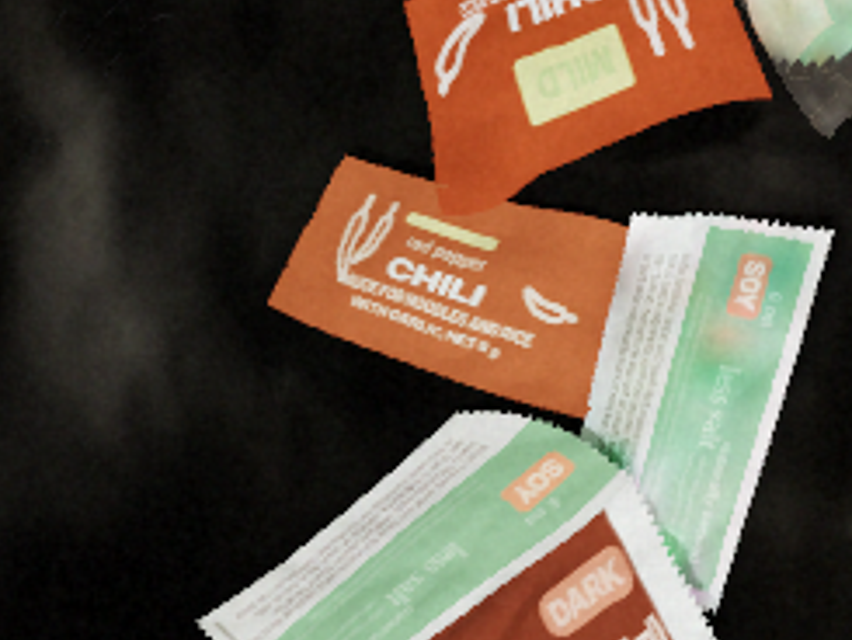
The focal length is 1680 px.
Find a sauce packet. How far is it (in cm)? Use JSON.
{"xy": [735, 318], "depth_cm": 34.9}
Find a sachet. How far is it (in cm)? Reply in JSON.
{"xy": [328, 613], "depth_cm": 36.0}
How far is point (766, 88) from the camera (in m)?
0.361
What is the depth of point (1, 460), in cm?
39.4
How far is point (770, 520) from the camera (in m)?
0.341
